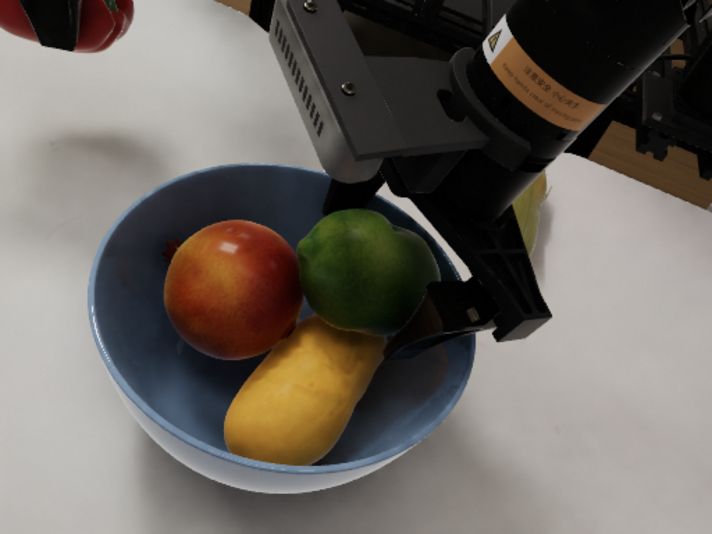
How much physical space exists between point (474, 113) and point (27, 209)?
33.9 cm

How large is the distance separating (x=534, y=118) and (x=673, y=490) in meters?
0.309

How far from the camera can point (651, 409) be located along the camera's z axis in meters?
0.479

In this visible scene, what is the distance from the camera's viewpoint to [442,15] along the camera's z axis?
0.787m

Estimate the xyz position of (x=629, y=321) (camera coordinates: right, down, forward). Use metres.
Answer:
(0.226, 0.045, 0.537)

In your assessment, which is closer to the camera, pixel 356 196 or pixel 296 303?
pixel 296 303

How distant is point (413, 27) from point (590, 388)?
1.652 ft

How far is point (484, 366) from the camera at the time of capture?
0.466 metres

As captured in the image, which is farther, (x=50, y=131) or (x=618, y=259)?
(x=618, y=259)

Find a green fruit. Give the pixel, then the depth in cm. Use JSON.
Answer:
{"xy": [359, 266], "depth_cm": 33.2}

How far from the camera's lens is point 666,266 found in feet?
1.972

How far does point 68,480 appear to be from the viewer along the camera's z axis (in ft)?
1.122

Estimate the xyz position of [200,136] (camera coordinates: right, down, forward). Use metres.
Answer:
(-0.132, -0.111, 0.554)

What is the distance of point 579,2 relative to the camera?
0.758 feet

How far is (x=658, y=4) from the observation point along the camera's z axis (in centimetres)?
22.1

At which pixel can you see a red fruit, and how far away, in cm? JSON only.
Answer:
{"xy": [219, 301], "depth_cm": 33.2}

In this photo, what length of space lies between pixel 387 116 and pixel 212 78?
0.414 metres

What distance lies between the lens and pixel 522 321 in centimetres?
27.5

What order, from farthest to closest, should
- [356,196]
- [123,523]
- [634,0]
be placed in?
1. [356,196]
2. [123,523]
3. [634,0]
